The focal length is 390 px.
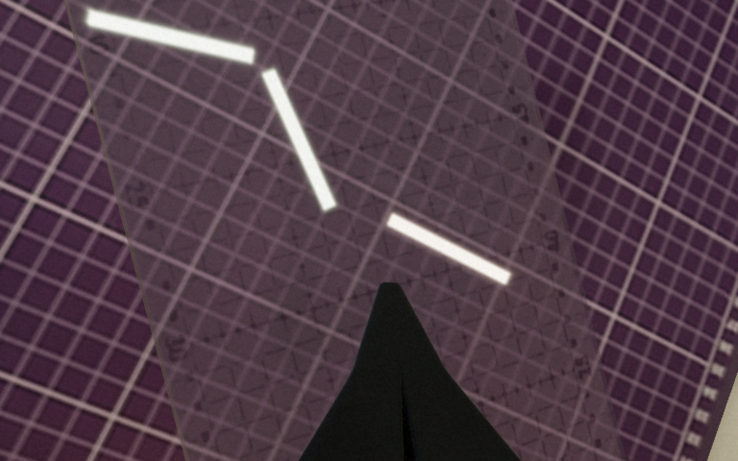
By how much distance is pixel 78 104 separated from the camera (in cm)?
12.1

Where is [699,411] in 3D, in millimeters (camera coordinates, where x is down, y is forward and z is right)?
(74, 159, 135)

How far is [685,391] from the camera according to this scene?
15.9cm

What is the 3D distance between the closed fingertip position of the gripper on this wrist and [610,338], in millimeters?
108

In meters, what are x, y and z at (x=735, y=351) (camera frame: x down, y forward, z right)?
(0.051, 0.164, 0.154)

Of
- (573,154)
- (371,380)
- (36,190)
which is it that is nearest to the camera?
(371,380)

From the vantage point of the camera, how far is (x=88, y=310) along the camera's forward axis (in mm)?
120

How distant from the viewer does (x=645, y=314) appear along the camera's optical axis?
156 millimetres

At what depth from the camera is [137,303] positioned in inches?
4.82

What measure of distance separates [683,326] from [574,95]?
10.4cm

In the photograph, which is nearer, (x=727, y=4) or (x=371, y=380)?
(x=371, y=380)

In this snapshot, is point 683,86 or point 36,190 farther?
point 683,86

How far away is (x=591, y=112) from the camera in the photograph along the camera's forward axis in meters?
0.15

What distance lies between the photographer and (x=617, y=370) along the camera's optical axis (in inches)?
6.03

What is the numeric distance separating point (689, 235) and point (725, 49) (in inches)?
3.27

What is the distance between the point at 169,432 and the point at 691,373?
7.79 inches

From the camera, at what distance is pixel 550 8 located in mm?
153

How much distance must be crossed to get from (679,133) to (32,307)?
0.797 feet

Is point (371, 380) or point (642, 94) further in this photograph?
point (642, 94)

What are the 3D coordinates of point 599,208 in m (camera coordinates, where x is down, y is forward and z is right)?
(-0.009, 0.154, 0.091)

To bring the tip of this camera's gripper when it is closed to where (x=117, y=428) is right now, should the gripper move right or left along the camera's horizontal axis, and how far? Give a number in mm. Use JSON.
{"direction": "left", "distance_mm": 82}

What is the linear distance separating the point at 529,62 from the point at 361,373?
5.49 inches

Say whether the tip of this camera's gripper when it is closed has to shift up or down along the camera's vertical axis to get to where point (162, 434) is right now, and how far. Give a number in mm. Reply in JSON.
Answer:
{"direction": "down", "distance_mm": 47}

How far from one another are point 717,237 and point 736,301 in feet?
0.09

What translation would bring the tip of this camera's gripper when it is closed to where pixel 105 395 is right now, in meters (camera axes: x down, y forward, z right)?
(0.033, 0.021, -0.086)

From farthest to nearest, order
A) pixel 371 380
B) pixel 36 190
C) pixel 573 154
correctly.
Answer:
pixel 573 154, pixel 36 190, pixel 371 380

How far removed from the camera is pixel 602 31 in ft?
0.52
